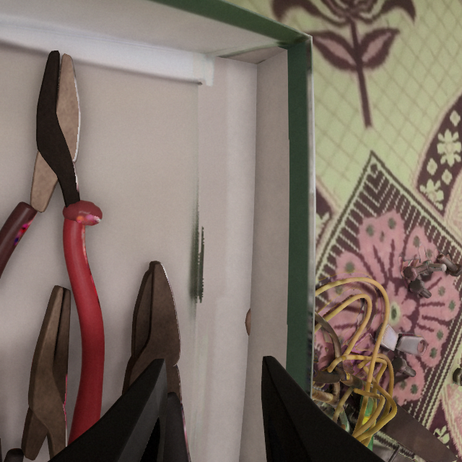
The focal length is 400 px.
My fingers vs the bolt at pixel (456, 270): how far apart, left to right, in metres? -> 0.198 right
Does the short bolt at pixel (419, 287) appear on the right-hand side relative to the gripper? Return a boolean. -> true
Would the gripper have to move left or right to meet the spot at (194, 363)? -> left
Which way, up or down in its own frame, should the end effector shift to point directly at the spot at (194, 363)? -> down
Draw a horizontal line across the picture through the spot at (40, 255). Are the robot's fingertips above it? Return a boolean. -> false
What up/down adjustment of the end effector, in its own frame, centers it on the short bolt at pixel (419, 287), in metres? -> 0.080 down
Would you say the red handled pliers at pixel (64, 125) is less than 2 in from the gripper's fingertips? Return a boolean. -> false
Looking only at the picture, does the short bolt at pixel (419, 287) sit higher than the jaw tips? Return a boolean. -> true
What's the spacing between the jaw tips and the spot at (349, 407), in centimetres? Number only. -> 21.9
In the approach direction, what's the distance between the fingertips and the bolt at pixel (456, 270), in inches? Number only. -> 7.7
